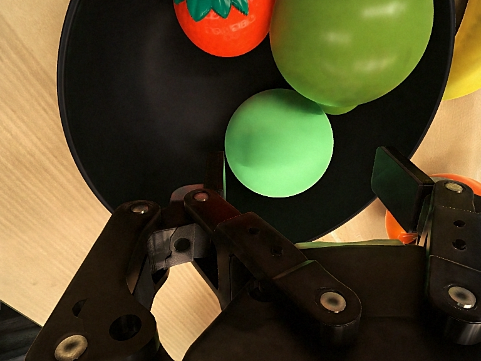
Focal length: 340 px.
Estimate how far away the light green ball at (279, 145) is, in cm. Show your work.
Real size ≈ 5.7 cm
Endpoints: (279, 88), (279, 197)
Size in the image = 197 − 88 = 109 px
Distance from the camera = focal length × real size / size in the image = 340 × 5.7 / 109 = 17.8 cm
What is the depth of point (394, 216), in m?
0.139
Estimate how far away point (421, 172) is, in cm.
13.0
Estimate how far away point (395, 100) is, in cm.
18.9
